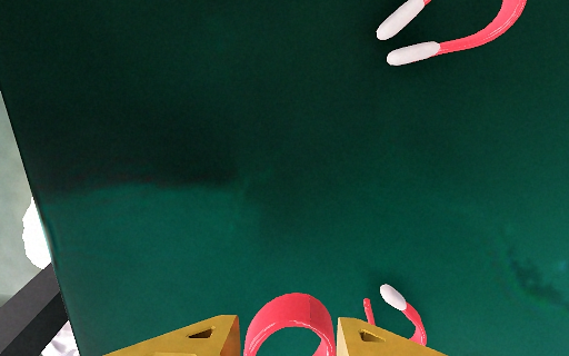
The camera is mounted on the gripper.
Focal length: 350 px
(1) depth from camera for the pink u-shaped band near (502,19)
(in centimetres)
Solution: 9.9 cm
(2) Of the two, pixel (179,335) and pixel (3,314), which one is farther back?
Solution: Pixel (3,314)
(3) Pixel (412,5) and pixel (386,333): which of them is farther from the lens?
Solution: Pixel (412,5)
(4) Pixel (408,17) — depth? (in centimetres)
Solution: 9.9 cm
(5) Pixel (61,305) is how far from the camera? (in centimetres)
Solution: 37.7 cm
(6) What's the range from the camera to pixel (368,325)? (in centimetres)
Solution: 8.0 cm
